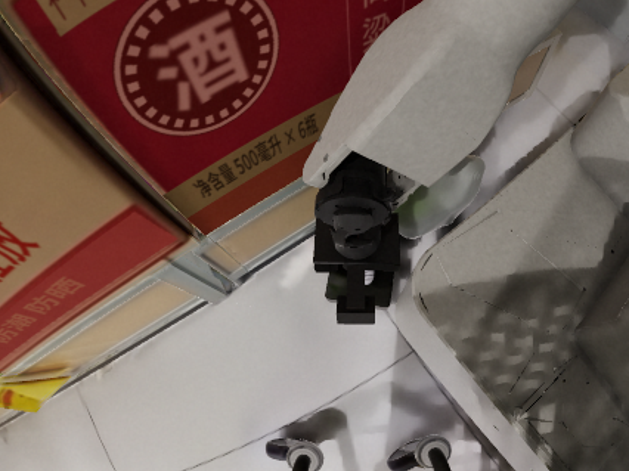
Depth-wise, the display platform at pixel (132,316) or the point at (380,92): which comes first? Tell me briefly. The point at (380,92) is the nearer one.
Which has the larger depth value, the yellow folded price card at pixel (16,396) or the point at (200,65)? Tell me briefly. The yellow folded price card at pixel (16,396), I'd say.
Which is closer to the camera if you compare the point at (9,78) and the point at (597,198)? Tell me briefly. Pretty sure it's the point at (9,78).
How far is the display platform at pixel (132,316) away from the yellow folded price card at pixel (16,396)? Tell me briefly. They're about 25.5cm apart.
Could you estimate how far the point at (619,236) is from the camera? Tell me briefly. Estimated at 29.9cm.
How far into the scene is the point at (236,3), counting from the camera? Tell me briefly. Close to 19.4cm.
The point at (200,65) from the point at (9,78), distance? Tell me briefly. Roughly 13.4cm.
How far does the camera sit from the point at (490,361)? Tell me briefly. The depth is 28.5cm.
